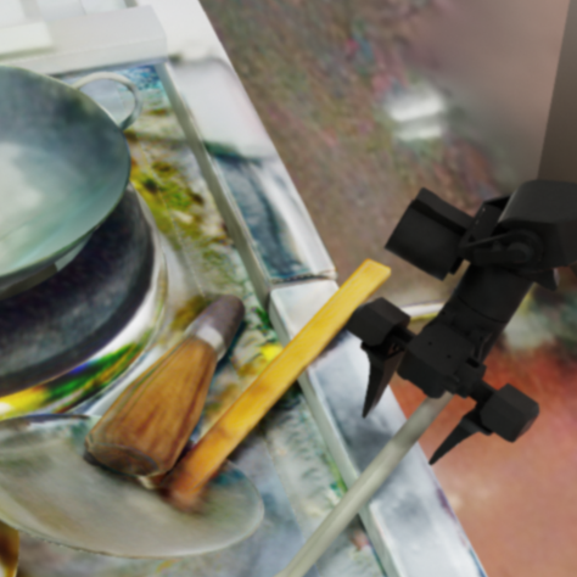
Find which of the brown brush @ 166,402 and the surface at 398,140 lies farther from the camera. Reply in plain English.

It would be the surface at 398,140.

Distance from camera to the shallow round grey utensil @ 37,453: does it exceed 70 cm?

Yes

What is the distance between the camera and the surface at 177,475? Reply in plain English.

About 154 cm.

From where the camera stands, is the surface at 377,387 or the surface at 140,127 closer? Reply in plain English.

That's the surface at 377,387.

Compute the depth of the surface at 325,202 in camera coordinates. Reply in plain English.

Around 323 cm.

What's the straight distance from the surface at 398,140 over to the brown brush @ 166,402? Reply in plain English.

They're about 192 cm apart.

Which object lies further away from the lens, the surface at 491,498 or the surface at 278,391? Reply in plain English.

The surface at 491,498 lies farther out.

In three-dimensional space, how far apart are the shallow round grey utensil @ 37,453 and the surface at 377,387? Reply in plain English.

Around 34 cm, point to point.

